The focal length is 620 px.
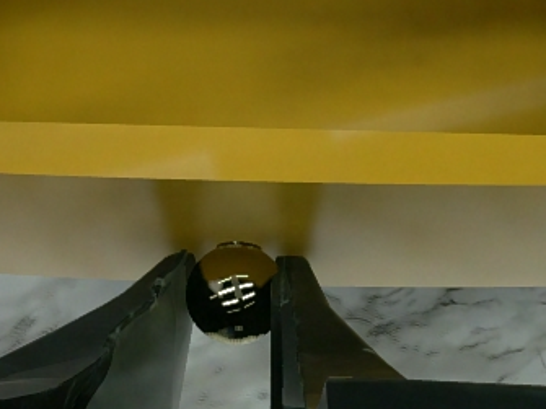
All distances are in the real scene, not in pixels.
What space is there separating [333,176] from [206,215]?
0.097ft

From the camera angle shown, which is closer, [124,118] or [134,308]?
[134,308]

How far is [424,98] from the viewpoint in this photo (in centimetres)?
19.2

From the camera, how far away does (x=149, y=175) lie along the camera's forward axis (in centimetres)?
10.4

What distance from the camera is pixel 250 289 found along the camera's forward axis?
12.7 cm

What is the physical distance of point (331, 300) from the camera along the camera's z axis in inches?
11.64

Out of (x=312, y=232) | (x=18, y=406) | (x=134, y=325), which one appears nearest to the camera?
(x=18, y=406)

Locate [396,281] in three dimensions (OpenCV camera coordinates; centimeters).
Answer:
(3.4, 2.1, 16.8)

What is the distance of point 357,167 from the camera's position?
0.10 metres

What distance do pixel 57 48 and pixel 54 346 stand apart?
0.14 m

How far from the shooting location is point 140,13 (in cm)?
20.5

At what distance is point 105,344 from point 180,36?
0.13 metres

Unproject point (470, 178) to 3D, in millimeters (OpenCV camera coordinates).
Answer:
(33, -4, 102)

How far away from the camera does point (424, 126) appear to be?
0.19 metres

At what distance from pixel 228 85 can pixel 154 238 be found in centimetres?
7.5

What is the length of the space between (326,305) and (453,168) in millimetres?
33

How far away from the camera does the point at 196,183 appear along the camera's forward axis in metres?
0.10

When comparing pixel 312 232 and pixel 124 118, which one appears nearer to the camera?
pixel 312 232

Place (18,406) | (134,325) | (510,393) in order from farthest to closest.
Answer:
(134,325) > (18,406) > (510,393)

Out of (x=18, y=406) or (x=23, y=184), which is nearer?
(x=18, y=406)

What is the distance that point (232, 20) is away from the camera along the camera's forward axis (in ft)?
0.67

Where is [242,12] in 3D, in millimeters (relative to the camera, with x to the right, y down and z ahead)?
(-10, -63, 204)

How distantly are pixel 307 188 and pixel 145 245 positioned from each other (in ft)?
0.17
